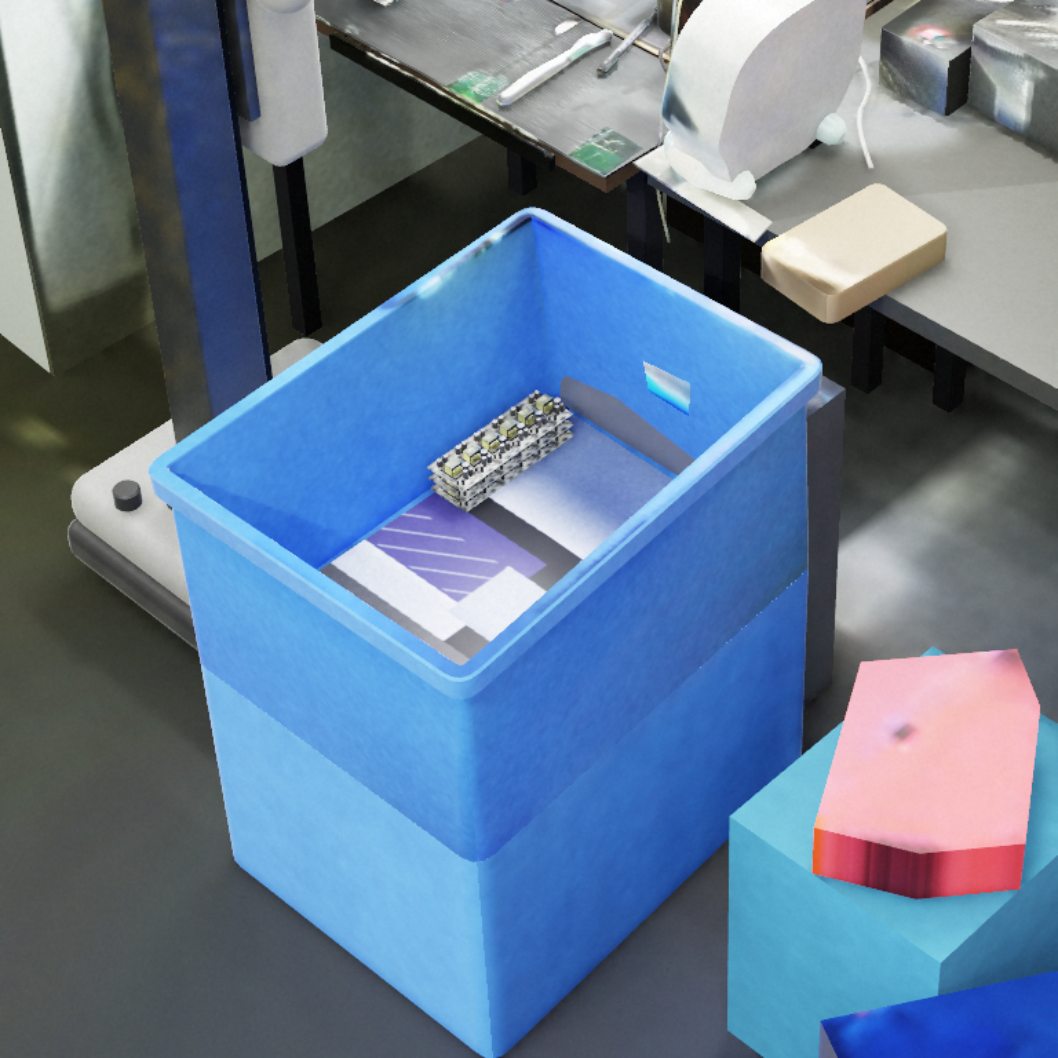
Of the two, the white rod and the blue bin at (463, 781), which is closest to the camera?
The blue bin.
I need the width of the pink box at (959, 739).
Approximately 0.22 meters.
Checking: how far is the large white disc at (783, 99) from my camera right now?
Approximately 3.58 meters.
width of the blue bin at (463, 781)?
Approximately 0.74 meters.
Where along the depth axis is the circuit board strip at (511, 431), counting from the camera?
Approximately 3.83 meters.
